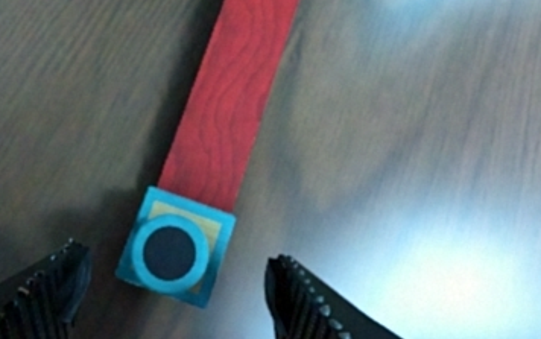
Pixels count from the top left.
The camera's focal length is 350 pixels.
<question>Guess how far the turquoise toy located at (178, 250) is from the lens.
A. 39mm
B. 81mm</question>
<answer>B. 81mm</answer>
<question>Guess how far the plank located at (228, 131) is from the lens.
A. 39mm
B. 137mm
C. 90mm
D. 59mm</question>
<answer>B. 137mm</answer>
<question>Guess how far the spot at pixel (63, 164) is from the lens.
A. 51mm
B. 133mm
C. 82mm</question>
<answer>B. 133mm</answer>
<question>Guess how far the spot at pixel (160, 78) is from the lens.
A. 155mm
B. 383mm
C. 244mm</question>
<answer>A. 155mm</answer>
<question>Guess how far the spot at pixel (497, 323) is from the lens.
A. 249mm
B. 171mm</question>
<answer>B. 171mm</answer>
<question>Guess how far the spot at pixel (131, 57) is from the lens.
A. 229mm
B. 69mm
C. 154mm
D. 103mm</question>
<answer>C. 154mm</answer>
